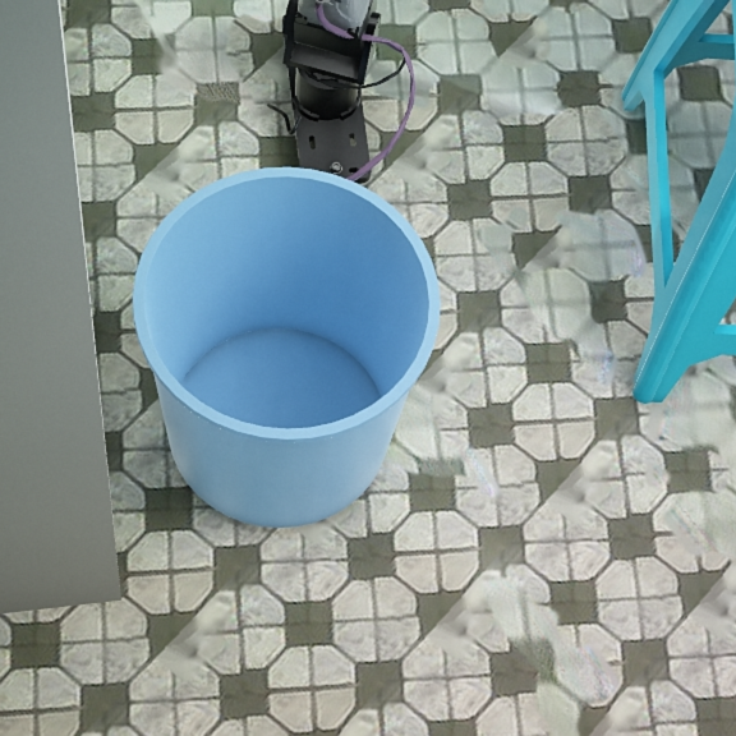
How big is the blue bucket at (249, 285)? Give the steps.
Real size: about 33.1 cm
Edge pixels: (246, 171), (346, 507)
Apparent size = sqrt((346 - 246)^2 + (507 - 171)^2) = 351 px
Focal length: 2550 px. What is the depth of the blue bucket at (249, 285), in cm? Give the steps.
Distance = focal length * real size / apparent size = 2550 * 33.1 / 351 = 240.5 cm
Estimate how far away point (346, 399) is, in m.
2.435
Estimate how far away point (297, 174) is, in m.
2.243
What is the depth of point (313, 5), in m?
2.392
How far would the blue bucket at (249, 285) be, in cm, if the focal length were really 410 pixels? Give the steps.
Distance = focal length * real size / apparent size = 410 * 33.1 / 351 = 38.7 cm
